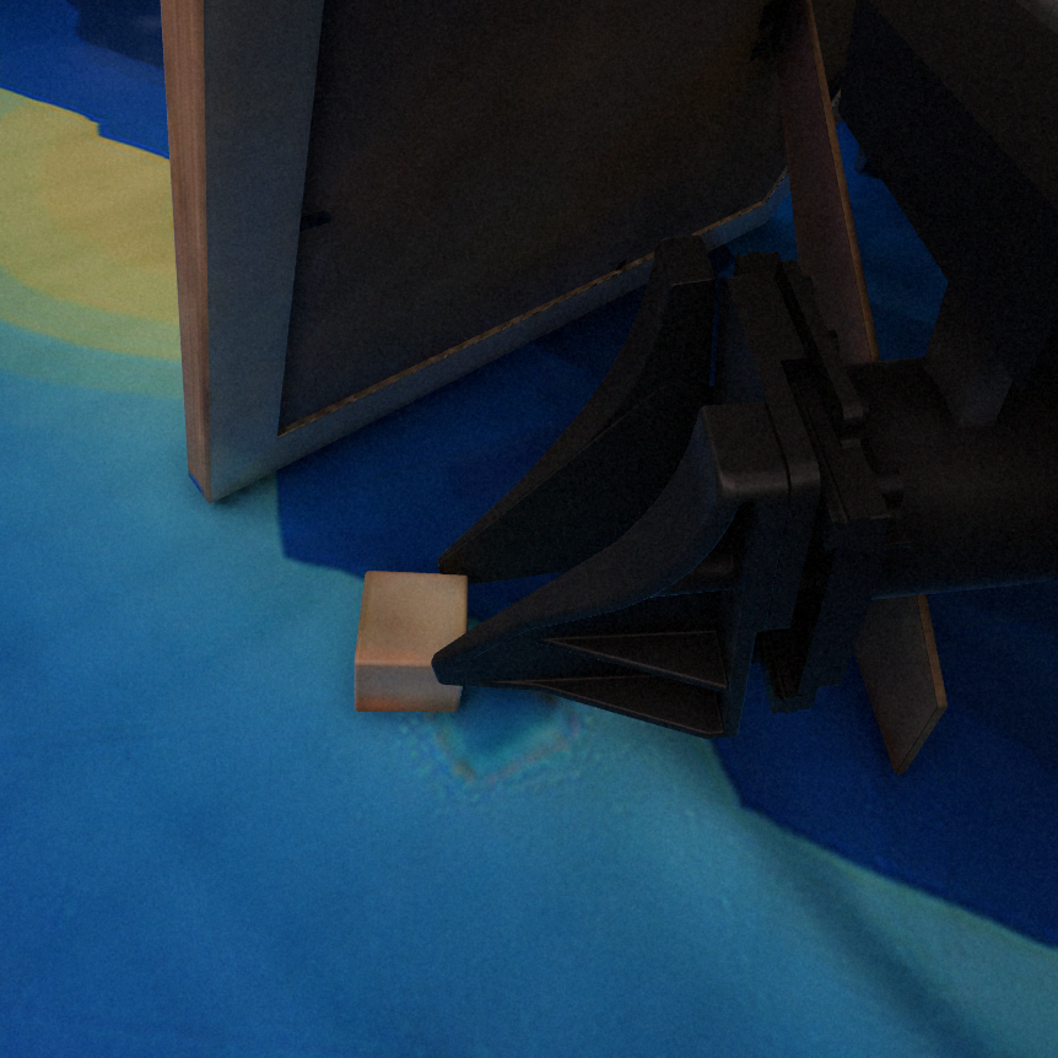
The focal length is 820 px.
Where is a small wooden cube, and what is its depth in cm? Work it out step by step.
Position in the image: (395, 662)
Endpoints: (408, 711), (414, 572)
Span in the image = sqrt((414 - 408)^2 + (711 - 572)^2) = 139 px
True span: about 4.0 cm
Depth = focal length * true span / span in the image = 820 * 4.0 / 139 = 23.6 cm
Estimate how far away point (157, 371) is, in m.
0.328
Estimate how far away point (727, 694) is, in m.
0.197
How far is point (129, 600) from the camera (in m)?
0.256
